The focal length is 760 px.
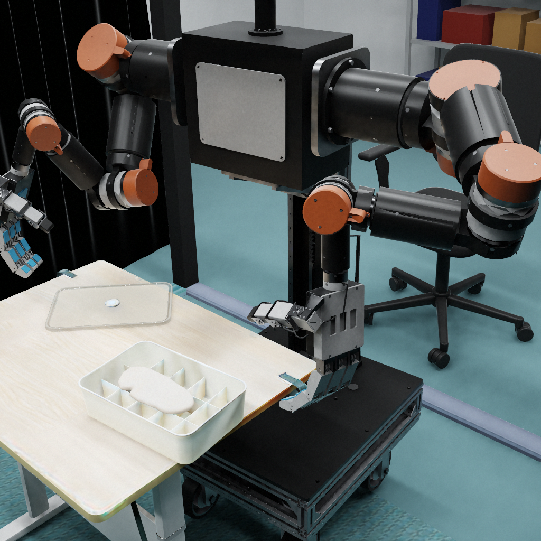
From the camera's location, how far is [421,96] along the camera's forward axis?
1.350 metres

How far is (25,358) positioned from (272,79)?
83.3cm

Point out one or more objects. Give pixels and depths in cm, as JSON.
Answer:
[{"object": "beige rounded slab", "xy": [162, 400], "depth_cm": 146.8}, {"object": "clear box lid", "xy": [87, 307], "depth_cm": 189.8}, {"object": "office chair", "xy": [438, 295], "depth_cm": 299.4}]

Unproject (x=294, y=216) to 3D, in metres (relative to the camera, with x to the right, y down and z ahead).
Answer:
(0.060, -0.136, 1.920)

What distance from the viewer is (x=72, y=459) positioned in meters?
1.418

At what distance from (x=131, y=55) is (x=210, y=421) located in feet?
2.835

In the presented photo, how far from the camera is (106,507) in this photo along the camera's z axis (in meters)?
1.307

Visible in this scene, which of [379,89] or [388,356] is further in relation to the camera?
[388,356]

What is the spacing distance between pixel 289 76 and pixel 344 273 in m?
0.432

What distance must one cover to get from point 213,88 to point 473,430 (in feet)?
4.874

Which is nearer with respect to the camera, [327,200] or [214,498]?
[327,200]

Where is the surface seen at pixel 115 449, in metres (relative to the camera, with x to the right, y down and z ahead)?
(-0.292, 0.338, 1.439)

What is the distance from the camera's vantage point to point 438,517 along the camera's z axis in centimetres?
214.0

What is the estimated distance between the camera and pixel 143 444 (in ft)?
4.737

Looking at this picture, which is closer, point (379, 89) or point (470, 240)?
point (470, 240)

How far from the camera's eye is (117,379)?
5.228 ft

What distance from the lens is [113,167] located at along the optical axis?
5.994 ft

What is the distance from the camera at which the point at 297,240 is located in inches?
77.05
